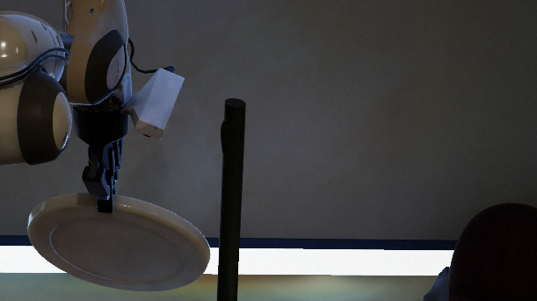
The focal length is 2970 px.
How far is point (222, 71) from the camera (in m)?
4.40
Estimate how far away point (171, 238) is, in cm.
414.6
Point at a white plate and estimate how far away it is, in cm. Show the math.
Location: (166, 258)
Edge pixels: (28, 224), (209, 260)
Size in pixels = √((209 − 28)² + (260 − 224)²) = 185 px
True size ≈ 26.1 cm
Depth = focal length × true size / size in pixels = 2970 × 26.1 / 185 = 419.0 cm
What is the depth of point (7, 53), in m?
3.53
